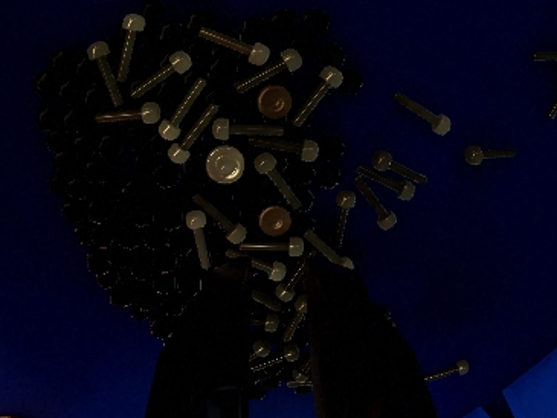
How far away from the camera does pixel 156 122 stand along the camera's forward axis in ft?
0.397

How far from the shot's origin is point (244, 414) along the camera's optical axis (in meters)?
0.057

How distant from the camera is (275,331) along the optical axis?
0.149m

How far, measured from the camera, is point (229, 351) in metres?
0.059

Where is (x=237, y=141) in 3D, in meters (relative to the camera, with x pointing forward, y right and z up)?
(0.125, -0.012, 0.020)

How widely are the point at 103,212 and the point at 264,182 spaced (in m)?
0.052

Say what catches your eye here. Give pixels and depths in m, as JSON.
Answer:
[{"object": "screw", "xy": [305, 154], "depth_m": 0.121}]

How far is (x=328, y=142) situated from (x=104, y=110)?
0.068 meters

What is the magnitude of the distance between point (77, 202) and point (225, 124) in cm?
5.4

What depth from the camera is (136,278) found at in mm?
135

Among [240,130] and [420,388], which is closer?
[420,388]

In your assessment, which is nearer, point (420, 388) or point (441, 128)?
point (420, 388)

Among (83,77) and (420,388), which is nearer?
(420,388)

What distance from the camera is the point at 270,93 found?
0.118 m

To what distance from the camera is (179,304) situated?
139mm

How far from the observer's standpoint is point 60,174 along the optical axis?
125 mm

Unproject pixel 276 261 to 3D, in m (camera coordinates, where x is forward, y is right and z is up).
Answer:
(0.136, 0.000, -0.017)

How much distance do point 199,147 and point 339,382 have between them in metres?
0.085
